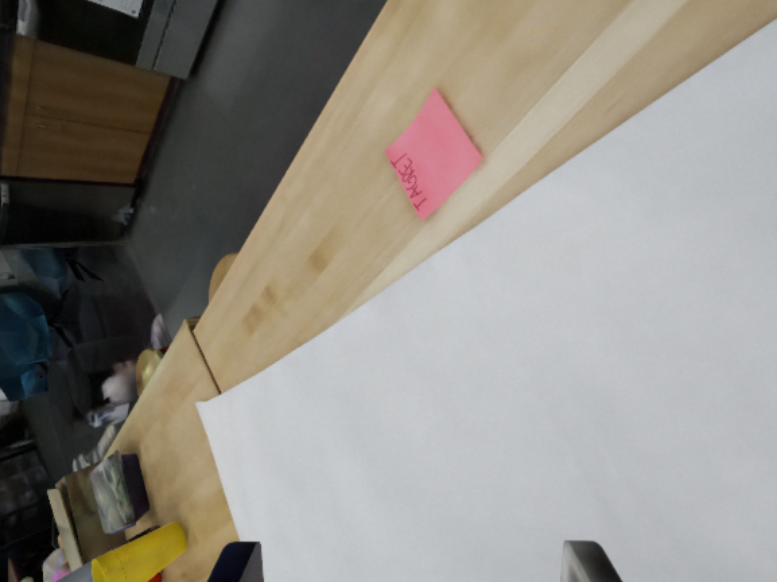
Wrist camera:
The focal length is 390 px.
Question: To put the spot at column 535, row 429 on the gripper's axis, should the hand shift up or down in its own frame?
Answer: Down.

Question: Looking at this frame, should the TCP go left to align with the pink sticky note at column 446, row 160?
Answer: No.

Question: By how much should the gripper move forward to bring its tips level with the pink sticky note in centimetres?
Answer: 24.8 cm.

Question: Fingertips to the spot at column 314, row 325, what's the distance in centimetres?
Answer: 36.3 cm.

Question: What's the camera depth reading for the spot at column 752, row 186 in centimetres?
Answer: 21.5 cm.

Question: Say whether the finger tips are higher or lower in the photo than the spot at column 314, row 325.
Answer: Lower.

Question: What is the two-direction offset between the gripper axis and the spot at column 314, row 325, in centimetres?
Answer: 10.0 cm left; 5.2 cm down.

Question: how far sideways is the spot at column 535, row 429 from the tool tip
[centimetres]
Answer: 10.4 cm right.

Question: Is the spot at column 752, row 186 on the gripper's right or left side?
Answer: Right.

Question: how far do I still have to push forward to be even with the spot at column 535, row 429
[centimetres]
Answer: 18.6 cm.

